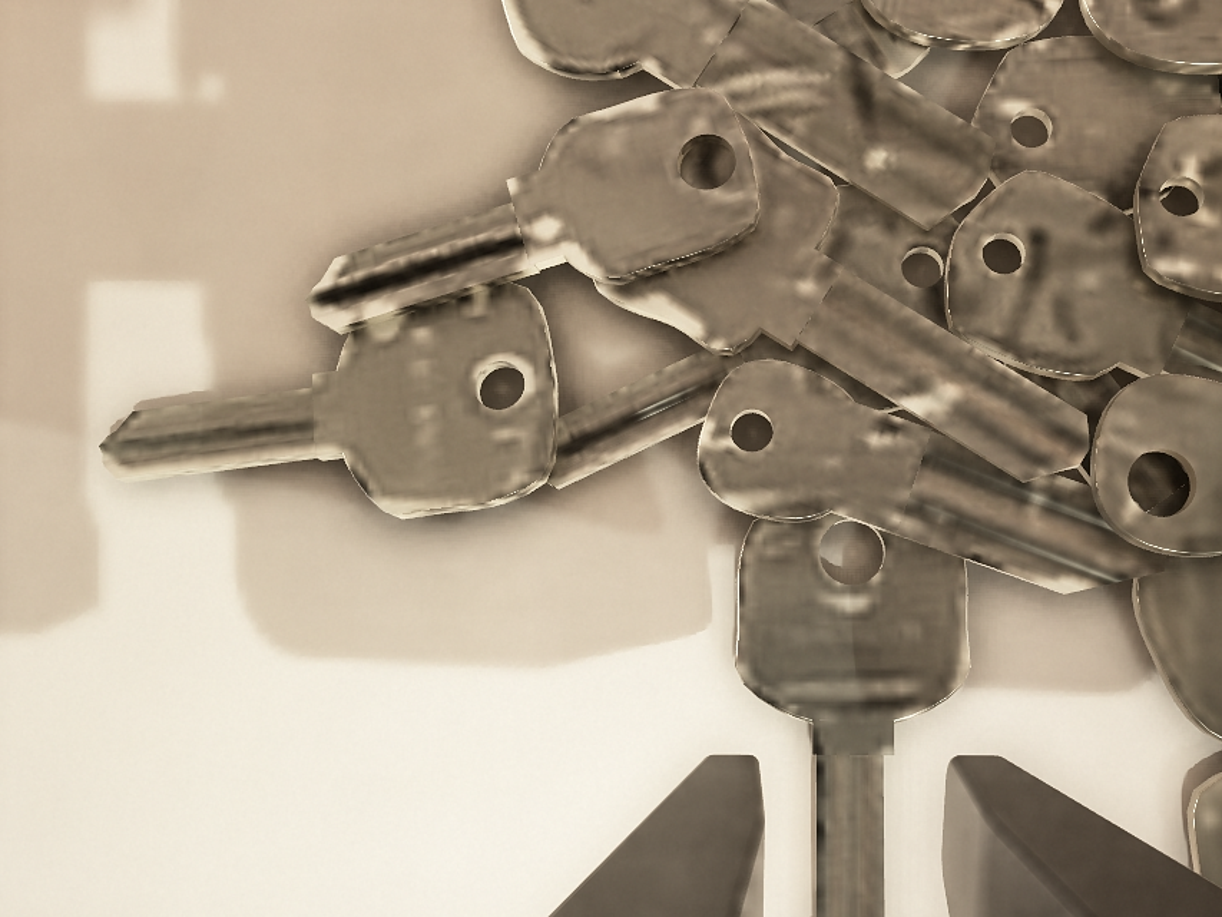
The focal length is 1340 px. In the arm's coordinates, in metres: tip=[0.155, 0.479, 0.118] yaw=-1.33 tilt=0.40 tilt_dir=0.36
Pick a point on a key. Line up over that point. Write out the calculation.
Key: at (851, 697)
Going straight down, the gripper lands at: (836, 789)
Error right in the image ≈ 0.002 m
Error up in the image ≈ 0.009 m
Image right, in the arm's axes = (cos(yaw), sin(yaw)) = (cos(-1.33), sin(-1.33)) = (0.238, -0.971)
Image up, in the arm's axes = (-sin(yaw), cos(yaw)) = (0.971, 0.238)
Move = error right × image right + error up × image up = 0.002 × (0.238, -0.971) + 0.009 × (0.971, 0.238) = (0.009, 0.000) m
Goal = tip + move = (0.155, 0.479) + (0.009, 0.000) = (0.164, 0.479) m
Length of the move = √(0.009² + 0.000²) = 0.009 m
Lined up to begin with (within 0.02 m)? 0.009 < 0.02, so yes
